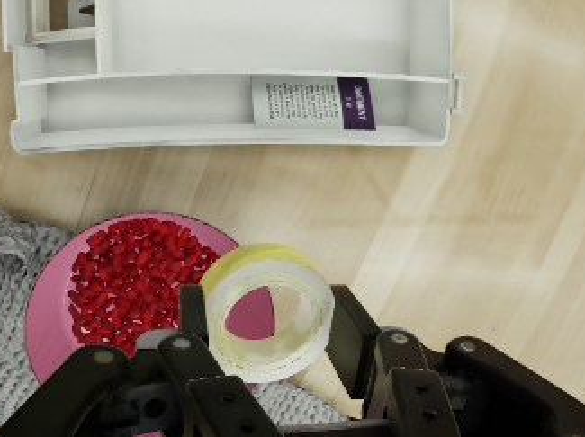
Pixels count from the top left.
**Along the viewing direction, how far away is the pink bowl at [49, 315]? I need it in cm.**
23

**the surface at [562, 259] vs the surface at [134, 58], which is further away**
surface at [562, 259]

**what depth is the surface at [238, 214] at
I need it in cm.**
27

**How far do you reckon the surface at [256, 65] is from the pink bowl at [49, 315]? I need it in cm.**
17

